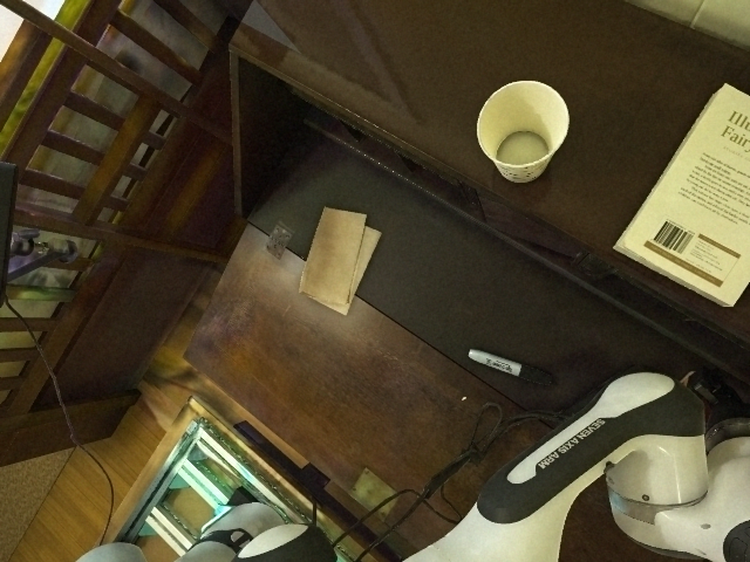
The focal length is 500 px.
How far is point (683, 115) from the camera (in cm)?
56.3
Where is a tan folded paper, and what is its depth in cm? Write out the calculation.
Pixel: (346, 231)
Endpoints: (317, 301), (356, 213)
Size in the image = √((356 − 317)² + (301 − 213)²) = 96 px
True size ≈ 18.1 cm
Depth = focal length × true size ÷ size in the image = 500 × 18.1 ÷ 96 = 94.3 cm
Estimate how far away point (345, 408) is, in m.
0.942
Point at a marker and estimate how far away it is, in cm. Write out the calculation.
Pixel: (515, 368)
Endpoints: (469, 352), (520, 370)
Size in the image = √((520 − 469)² + (370 − 352)²) = 54 px
True size ≈ 8.7 cm
Depth = focal length × true size ÷ size in the image = 500 × 8.7 ÷ 54 = 80.6 cm
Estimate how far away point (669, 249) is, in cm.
53.3
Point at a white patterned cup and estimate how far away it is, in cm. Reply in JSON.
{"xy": [518, 116], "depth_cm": 56.9}
